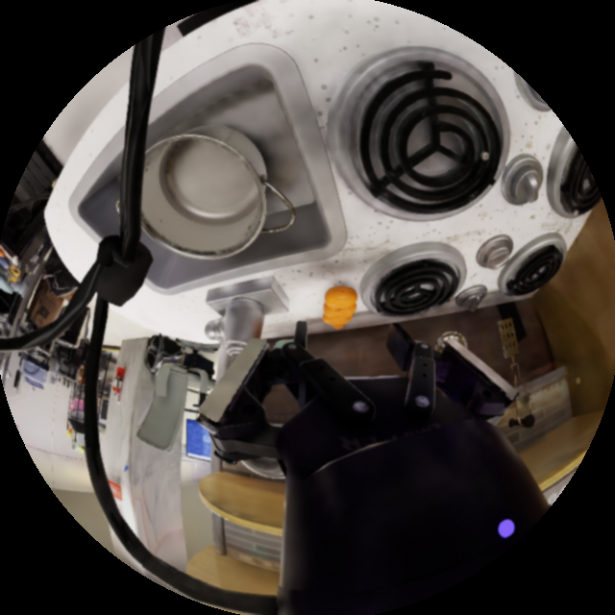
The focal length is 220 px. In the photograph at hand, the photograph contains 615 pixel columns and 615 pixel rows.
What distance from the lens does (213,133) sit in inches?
4.48

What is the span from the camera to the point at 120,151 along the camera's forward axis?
0.09 m

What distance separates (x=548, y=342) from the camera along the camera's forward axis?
20.7cm

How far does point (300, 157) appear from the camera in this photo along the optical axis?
171 mm

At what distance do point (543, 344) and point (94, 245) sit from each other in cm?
67.5

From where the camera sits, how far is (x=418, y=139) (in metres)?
0.09

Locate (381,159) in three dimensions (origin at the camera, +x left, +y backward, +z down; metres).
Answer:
(-0.043, -0.100, -0.086)

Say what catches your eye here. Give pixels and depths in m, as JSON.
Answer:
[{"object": "spatula", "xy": [509, 351], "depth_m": 0.193}, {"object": "silver metal pot", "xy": [225, 169], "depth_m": 0.175}, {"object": "hob knob", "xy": [519, 188], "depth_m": 0.096}, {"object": "grey rounded panel", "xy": [162, 408], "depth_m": 1.197}, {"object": "faucet", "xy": [264, 295], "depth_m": 0.228}, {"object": "orange lumpy toy", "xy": [338, 316], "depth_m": 0.257}]

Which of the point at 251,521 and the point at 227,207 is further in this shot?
the point at 227,207

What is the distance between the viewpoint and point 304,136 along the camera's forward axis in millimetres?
103

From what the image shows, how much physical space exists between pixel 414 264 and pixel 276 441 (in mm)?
191

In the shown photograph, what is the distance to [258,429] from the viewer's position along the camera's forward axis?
0.07 m

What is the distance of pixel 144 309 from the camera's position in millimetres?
290

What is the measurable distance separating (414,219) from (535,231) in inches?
7.00

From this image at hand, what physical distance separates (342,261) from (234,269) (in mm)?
110

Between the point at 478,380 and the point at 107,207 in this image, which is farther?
the point at 107,207

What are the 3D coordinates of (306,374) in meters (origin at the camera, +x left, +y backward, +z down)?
(0.001, -0.092, 0.029)
